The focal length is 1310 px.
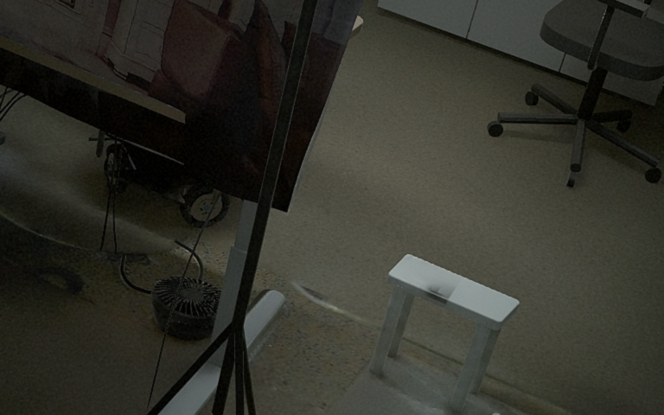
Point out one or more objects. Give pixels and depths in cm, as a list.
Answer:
- step stool (421,275): 333.3 cm

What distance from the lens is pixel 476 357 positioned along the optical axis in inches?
130.12

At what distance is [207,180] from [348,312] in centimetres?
109.4

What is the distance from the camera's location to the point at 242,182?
2647 millimetres

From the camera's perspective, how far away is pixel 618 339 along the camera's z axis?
3841 millimetres

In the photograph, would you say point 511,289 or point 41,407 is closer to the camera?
point 41,407

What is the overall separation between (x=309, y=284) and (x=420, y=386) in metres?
0.478

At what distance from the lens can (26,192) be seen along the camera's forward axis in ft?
12.519

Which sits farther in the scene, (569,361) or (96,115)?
(569,361)

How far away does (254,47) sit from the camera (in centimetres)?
249.0

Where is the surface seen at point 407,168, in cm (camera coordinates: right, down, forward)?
(25.5, -13.3, 443.2)

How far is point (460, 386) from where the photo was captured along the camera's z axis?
11.020ft

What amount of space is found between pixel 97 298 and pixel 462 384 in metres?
0.981

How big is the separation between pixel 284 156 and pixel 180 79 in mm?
254

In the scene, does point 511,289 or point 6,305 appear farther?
point 511,289

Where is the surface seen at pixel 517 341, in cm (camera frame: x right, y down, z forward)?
(52.5, 37.8, 372.3)

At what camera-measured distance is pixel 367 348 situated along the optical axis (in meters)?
3.541

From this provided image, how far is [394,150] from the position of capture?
4521 millimetres
